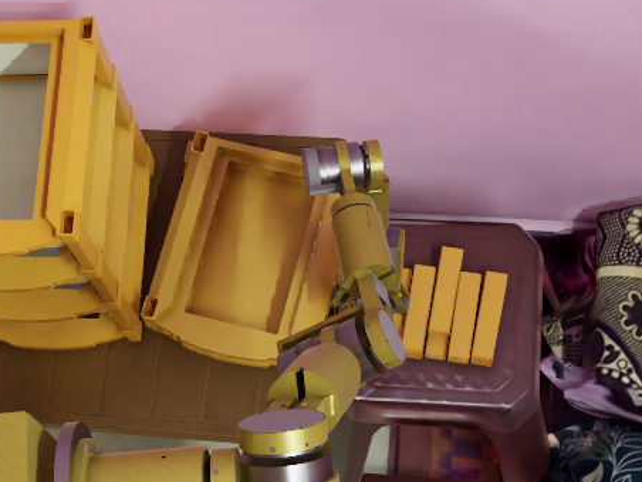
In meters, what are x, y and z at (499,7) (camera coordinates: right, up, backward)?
(0.243, 0.319, -2.127)

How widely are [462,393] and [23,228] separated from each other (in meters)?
0.73

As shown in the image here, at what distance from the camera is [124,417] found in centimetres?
243.1

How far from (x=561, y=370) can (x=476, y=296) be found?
1.078ft

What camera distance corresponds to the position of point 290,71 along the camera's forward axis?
2.36 m

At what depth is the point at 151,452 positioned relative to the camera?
1.59 meters

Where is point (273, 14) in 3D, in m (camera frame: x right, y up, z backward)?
(-0.068, 0.322, -2.195)

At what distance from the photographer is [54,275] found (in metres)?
2.16

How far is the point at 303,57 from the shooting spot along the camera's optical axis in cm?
231.2

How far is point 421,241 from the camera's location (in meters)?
2.44

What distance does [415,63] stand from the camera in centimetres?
230.0

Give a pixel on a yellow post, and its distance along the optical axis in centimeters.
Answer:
(452, 266), 237.8 centimeters

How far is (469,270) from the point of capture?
241.7 centimetres

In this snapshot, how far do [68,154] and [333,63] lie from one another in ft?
1.55

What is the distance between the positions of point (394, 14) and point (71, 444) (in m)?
0.88
